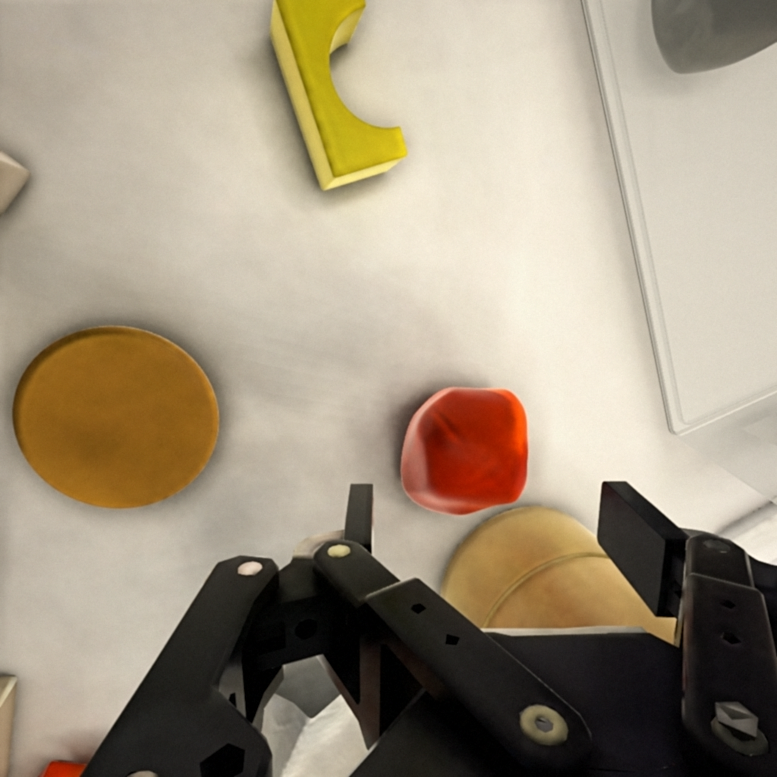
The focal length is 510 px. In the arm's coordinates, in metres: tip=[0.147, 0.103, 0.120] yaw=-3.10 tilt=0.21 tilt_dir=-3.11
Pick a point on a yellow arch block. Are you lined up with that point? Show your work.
Yellow arch block: at (308, 76)
Spot straight below the gripper: (454, 471)
Offset right in the image ≈ -0.047 m
Offset up in the image ≈ 0.139 m
Image right, in the arm's axes = (cos(yaw), sin(yaw)) = (cos(-3.10), sin(-3.10)) = (-0.999, -0.042)
Image up, in the arm's axes = (-sin(yaw), cos(yaw)) = (0.042, -0.999)
Move = offset right · image right + offset up · image up = -0.047 · (-0.999, -0.042) + 0.139 · (0.042, -0.999) = (0.053, -0.137) m
New position = tip + move = (0.147, 0.103) + (0.053, -0.137) = (0.200, -0.034) m
Distance to move = √(0.053² + (-0.137)²) = 0.147 m
Lined up (within 0.02 m)? 0.147 ≥ 0.02, so no
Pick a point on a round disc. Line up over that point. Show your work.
Round disc: at (150, 407)
Spot straight below the gripper: (454, 471)
Offset right in the image ≈ -0.113 m
Offset up in the image ≈ 0.022 m
Image right, in the arm's axes = (cos(yaw), sin(yaw)) = (cos(-3.10), sin(-3.10)) = (-0.999, -0.042)
Image up, in the arm's axes = (-sin(yaw), cos(yaw)) = (0.042, -0.999)
Move = offset right · image right + offset up · image up = -0.113 · (-0.999, -0.042) + 0.022 · (0.042, -0.999) = (0.114, -0.017) m
New position = tip + move = (0.147, 0.103) + (0.114, -0.017) = (0.261, 0.086) m
Distance to move = √(0.114² + (-0.017)²) = 0.115 m
Lined up to begin with (within 0.02 m)? 0.115 ≥ 0.02, so no
